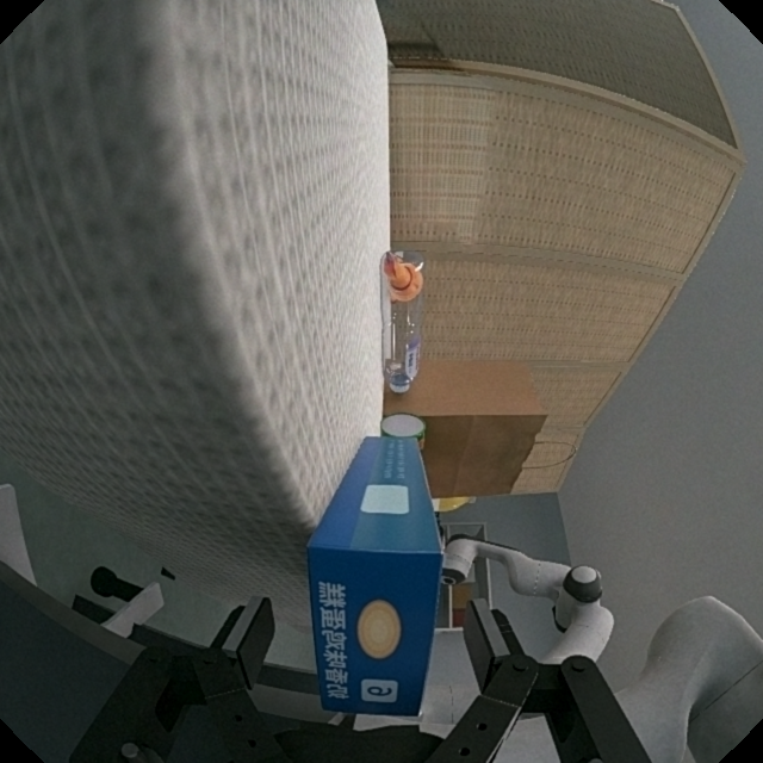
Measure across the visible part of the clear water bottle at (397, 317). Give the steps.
Real span ≈ 5.2 cm
Opposite edges: (381, 317), (420, 317)
Span in the image = 420 - 381 = 39 px
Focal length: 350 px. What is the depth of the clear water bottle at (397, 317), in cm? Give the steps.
Depth = focal length · real span / span in the image = 350 · 5.2 / 39 = 46.7 cm
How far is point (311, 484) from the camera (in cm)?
11.2
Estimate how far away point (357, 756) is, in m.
0.05
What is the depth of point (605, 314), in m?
1.00
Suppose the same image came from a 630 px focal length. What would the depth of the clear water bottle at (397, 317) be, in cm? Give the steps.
Depth = focal length · real span / span in the image = 630 · 5.2 / 39 = 84.0 cm
